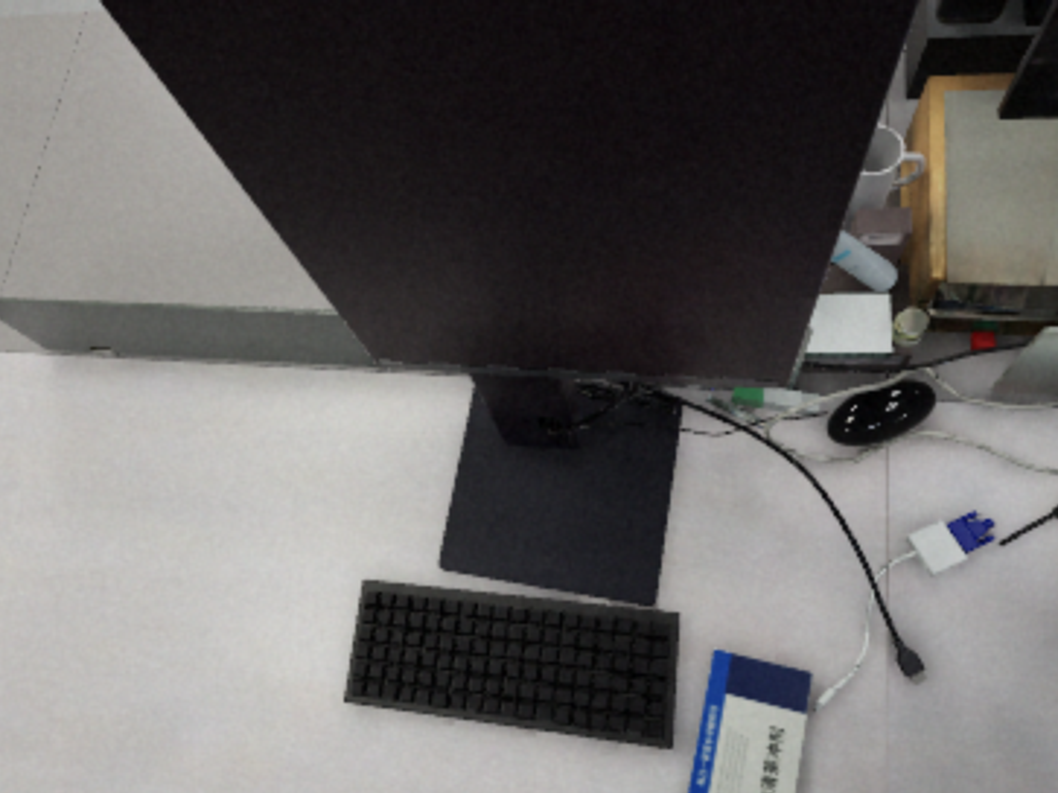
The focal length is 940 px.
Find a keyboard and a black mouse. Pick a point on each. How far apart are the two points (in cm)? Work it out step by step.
Keyboard: pixel (534, 669), depth ≈ 100.8 cm
Black mouse: pixel (899, 400), depth ≈ 99.4 cm
Difference across the image ≈ 48.1 cm
Depth difference = 100.8 − 99.4 = 1.4 cm
Straight-line distance = √(difference across the image² + depth difference²) = √(48.1² + 1.4²) = 48.1 cm
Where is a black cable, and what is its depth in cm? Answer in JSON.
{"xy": [916, 666], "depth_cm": 93.8}
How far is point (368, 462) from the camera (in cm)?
116.1
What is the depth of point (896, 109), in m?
1.146
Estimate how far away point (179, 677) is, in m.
1.129
